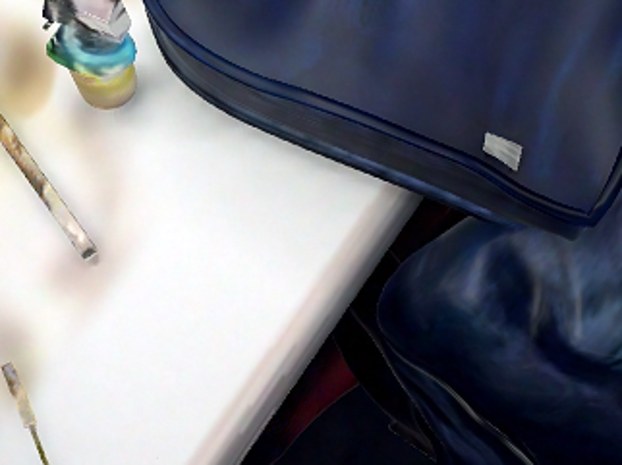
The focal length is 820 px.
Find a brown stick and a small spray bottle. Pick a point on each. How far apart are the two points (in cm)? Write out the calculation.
Brown stick: pixel (56, 205), depth ≈ 62.8 cm
Small spray bottle: pixel (91, 49), depth ≈ 56.5 cm
Offset in the image plane ≈ 11.7 cm
Depth offset = 62.8 - 56.5 = 6.3 cm
Total distance = sqrt(offset in the image plane^2 + depth offset^2) = sqrt(11.7^2 + 6.3^2) = 13.3 cm
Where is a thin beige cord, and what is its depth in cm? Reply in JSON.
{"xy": [18, 384], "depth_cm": 60.4}
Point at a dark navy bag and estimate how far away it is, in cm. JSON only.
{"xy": [454, 82], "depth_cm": 56.7}
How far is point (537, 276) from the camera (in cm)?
59.8
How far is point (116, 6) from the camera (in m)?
0.538
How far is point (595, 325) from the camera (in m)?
0.572
